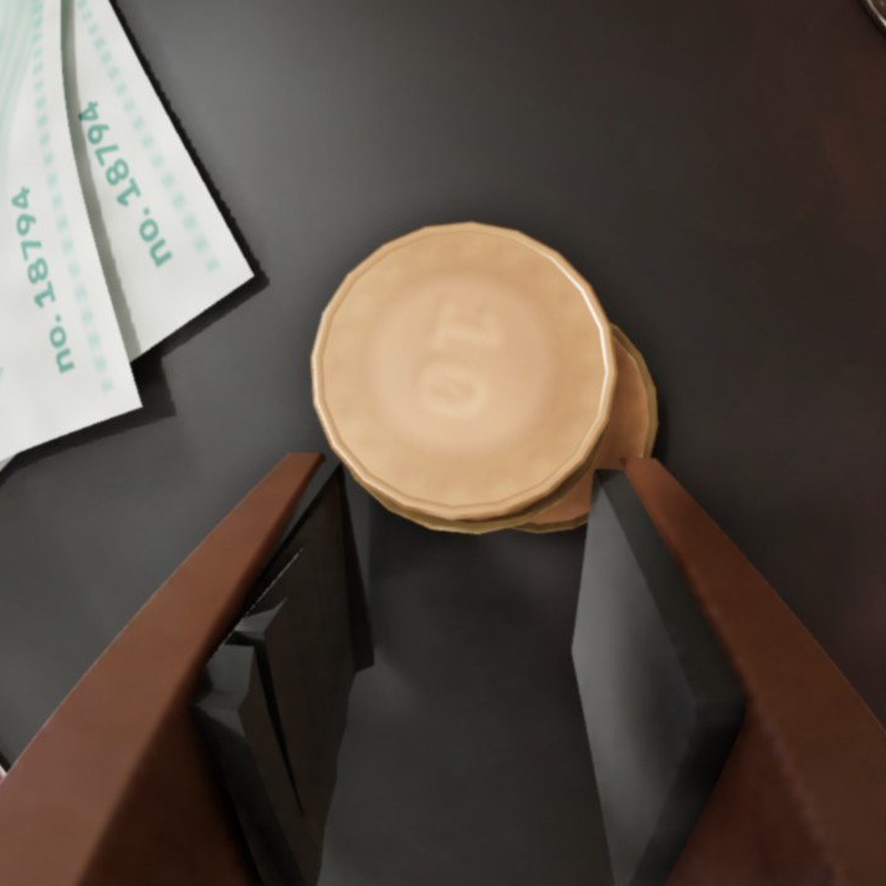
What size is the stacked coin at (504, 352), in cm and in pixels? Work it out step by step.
True size ≈ 2.6 cm
Opposite edges: (324, 430), (603, 310)
Size in the image = √((603 − 324)² + (430 − 310)²) = 304 px
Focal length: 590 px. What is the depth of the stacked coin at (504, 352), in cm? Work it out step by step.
Depth = focal length × true size / size in the image = 590 × 2.6 / 304 = 5.0 cm
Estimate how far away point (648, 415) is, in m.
0.064
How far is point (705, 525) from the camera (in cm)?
4.7
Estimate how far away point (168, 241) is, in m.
0.065
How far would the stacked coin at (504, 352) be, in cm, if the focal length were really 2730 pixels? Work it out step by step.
Depth = focal length × true size / size in the image = 2730 × 2.6 / 304 = 23.3 cm
